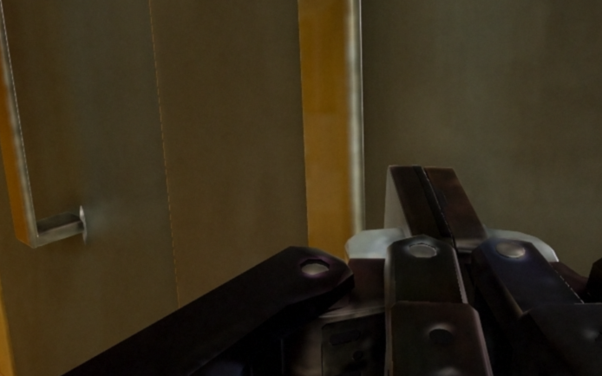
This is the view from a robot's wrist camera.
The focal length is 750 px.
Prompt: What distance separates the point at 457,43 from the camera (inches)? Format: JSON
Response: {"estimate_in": 8.0}

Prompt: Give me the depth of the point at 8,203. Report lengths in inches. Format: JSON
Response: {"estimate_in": 18.9}

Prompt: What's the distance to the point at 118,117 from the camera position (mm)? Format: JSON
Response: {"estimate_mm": 349}

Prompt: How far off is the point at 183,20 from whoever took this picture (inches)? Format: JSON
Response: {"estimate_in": 11.4}

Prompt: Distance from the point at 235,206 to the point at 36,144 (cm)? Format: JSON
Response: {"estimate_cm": 18.1}

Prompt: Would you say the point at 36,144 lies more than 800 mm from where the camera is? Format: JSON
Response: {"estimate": false}

